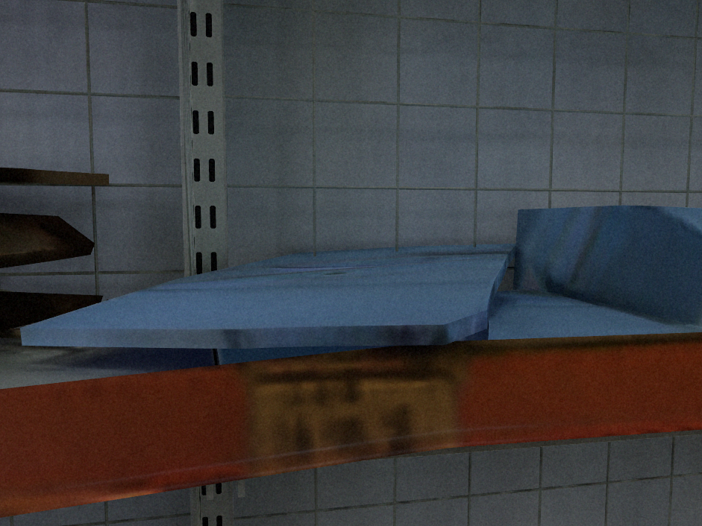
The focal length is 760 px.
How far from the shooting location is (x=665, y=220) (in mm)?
421

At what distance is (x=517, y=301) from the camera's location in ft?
1.609

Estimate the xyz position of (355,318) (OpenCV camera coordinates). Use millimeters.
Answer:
(2, 23, 312)

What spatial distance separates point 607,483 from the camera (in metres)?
0.669

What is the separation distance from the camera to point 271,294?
39.5 cm

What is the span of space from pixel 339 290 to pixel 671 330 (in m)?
0.168

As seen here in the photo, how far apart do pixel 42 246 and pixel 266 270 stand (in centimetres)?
14.2

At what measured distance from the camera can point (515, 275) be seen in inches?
24.18

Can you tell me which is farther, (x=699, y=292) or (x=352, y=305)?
(x=699, y=292)

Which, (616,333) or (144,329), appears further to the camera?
(616,333)

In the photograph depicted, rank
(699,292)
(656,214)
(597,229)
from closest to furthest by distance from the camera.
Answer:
(699,292) → (656,214) → (597,229)

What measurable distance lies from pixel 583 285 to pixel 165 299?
0.920 ft

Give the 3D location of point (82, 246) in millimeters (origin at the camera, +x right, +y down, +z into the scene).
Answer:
(-163, -9, 469)

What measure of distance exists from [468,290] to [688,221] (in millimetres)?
132

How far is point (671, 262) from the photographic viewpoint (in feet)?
1.355

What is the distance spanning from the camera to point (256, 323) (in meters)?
0.318

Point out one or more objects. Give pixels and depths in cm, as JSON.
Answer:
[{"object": "light blue slab", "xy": [328, 313], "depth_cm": 32.9}]

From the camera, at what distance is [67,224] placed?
480mm
